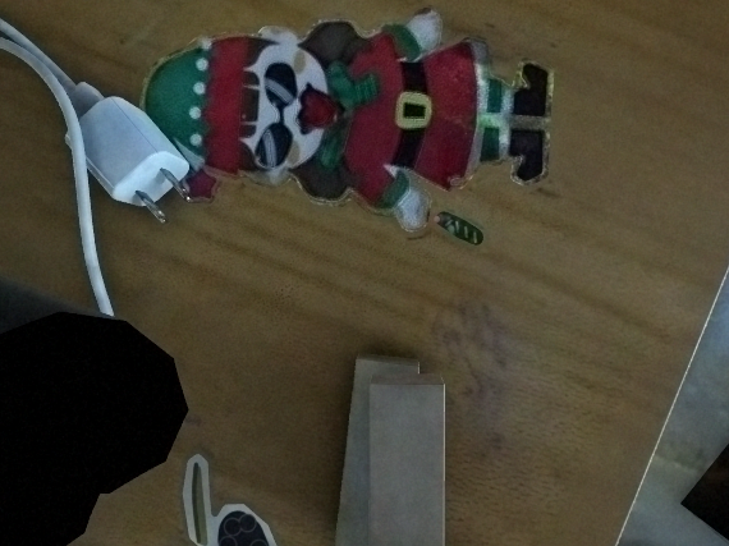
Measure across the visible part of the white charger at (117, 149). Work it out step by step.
Actual size: about 3.1 cm
Endpoints: (92, 172), (152, 120)
Apparent size = sqrt((152 - 92)^2 + (172 - 120)^2) = 79 px
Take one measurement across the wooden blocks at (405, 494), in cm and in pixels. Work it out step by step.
Actual size: about 2.4 cm
Endpoints: (369, 494), (443, 494)
Apparent size = 443 - 369 = 74 px
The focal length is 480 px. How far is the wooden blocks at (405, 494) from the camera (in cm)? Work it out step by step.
Depth = focal length * actual size / apparent size = 480 * 2.4 / 74 = 15.6 cm
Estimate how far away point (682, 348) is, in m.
0.198
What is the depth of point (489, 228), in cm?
19.8
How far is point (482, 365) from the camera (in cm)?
19.8
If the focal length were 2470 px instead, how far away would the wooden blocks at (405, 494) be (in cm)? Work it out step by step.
Depth = focal length * actual size / apparent size = 2470 * 2.4 / 74 = 80.1 cm
